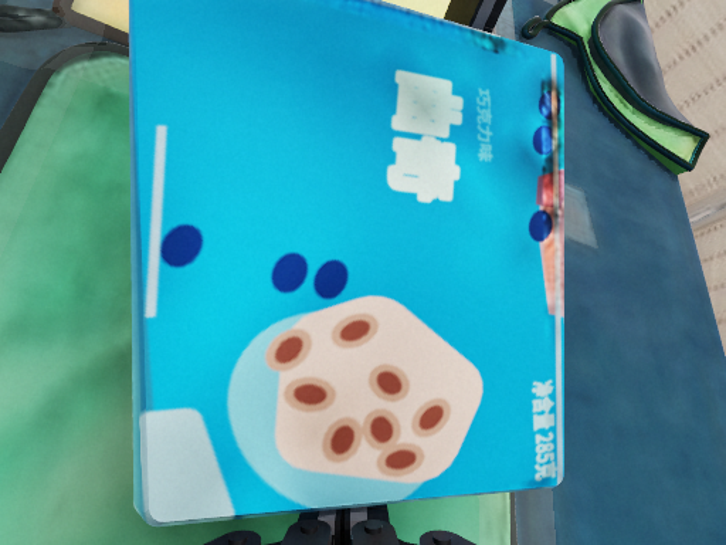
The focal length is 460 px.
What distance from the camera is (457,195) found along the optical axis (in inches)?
6.12

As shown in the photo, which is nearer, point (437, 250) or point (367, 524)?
point (367, 524)

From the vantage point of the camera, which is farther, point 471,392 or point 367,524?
point 471,392

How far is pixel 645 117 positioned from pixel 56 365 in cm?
51.5

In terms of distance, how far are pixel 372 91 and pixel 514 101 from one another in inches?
2.21

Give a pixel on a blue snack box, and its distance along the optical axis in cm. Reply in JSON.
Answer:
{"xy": [325, 284], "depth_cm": 13.6}

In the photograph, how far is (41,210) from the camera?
0.683ft

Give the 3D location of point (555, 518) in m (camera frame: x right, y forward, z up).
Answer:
(0.106, 0.256, -0.136)

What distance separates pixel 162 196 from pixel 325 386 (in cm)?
6.8

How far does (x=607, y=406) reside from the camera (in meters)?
0.303

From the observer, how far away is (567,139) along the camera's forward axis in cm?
40.1

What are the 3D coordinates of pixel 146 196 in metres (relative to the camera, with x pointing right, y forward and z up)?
(-0.056, 0.119, 0.019)

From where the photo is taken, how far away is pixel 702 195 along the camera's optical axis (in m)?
0.848

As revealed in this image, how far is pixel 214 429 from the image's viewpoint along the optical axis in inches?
4.79

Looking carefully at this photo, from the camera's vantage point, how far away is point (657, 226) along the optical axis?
40.5 centimetres

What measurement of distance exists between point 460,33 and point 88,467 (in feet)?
0.696

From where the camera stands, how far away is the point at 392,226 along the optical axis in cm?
14.5

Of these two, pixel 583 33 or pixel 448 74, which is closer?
pixel 448 74
